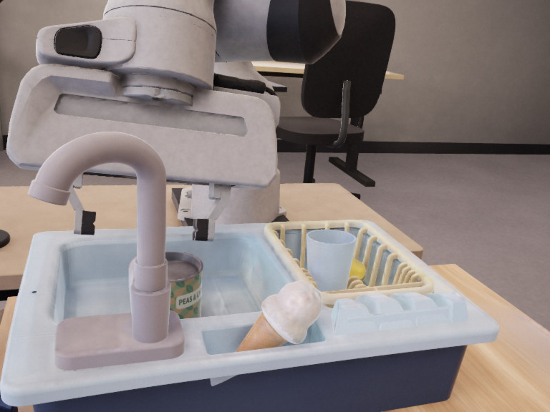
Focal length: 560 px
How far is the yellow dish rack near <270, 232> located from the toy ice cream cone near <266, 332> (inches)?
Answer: roughly 8.1 in
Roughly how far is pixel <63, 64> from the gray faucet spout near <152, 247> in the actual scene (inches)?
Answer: roughly 6.0 in
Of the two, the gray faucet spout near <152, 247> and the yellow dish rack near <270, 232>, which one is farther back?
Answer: the yellow dish rack
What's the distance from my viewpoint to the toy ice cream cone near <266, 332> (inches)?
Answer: roughly 16.7 in
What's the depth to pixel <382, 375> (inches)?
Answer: roughly 18.2 in
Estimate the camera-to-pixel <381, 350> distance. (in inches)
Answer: roughly 17.3 in
